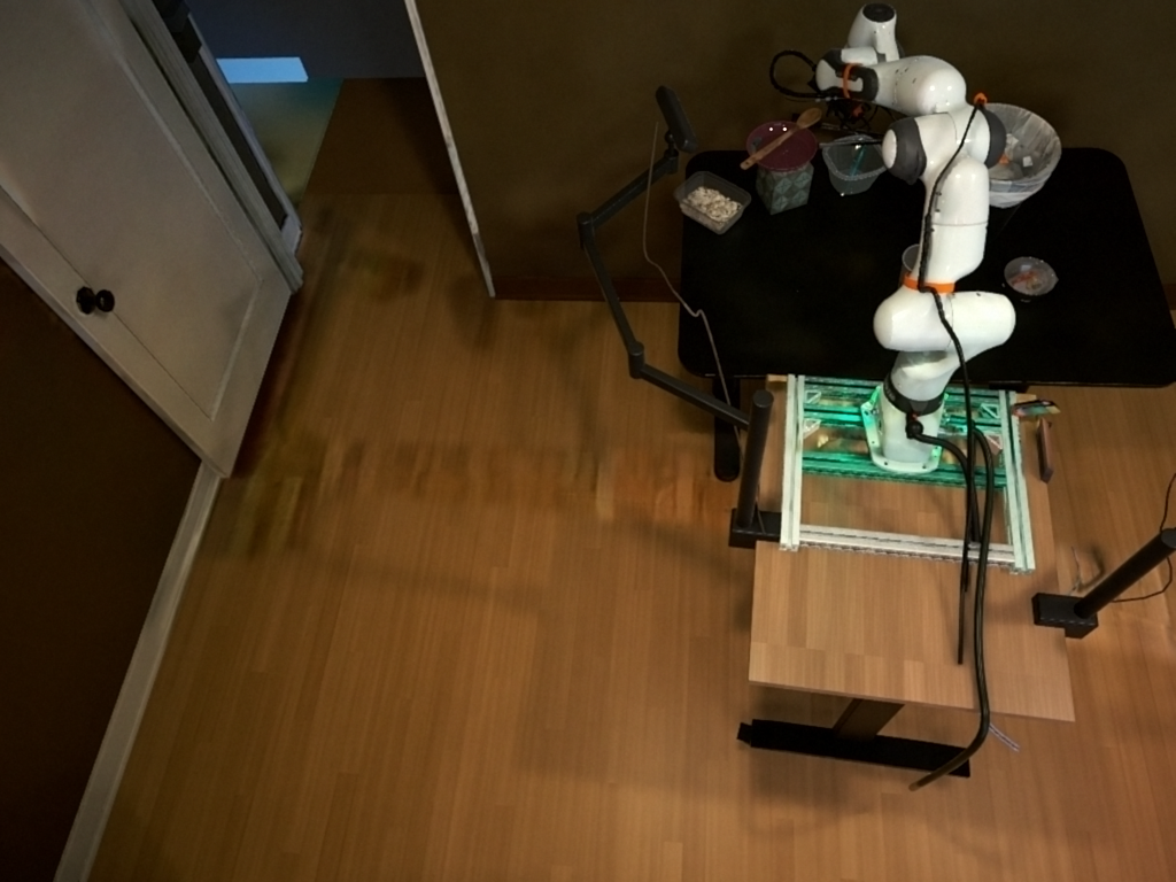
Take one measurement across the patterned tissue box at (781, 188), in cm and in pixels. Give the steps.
Physical size ≈ 15.2 cm
Edges: (755, 190), (809, 187)
Size in the image = sqrt((809 - 755)^2 + (190 - 187)^2) = 54 px
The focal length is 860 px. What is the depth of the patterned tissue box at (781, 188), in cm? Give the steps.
Distance from the camera = focal length * physical size / size in the image = 860 * 15.2 / 54 = 242.1 cm
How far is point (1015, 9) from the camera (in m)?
2.124
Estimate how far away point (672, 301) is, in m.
3.168
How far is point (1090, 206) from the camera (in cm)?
232.7
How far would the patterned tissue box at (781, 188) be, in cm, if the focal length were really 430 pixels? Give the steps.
Distance from the camera = focal length * physical size / size in the image = 430 * 15.2 / 54 = 121.0 cm
